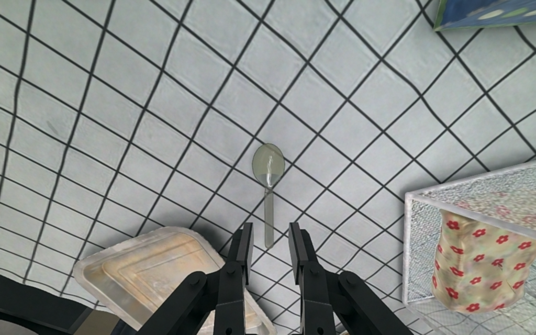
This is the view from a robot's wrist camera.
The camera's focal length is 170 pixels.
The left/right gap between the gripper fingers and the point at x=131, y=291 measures 7.7 inches left.
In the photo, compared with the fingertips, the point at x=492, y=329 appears lower.
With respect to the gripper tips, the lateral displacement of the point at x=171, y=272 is 5.1 inches left.
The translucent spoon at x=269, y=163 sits 2.7 inches from the gripper's fingertips.
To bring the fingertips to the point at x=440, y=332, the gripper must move 8.3 inches right, 6.6 inches down and 0.7 inches forward.
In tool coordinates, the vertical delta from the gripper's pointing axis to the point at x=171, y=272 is 4.4 inches down.
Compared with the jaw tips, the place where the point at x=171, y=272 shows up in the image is lower.
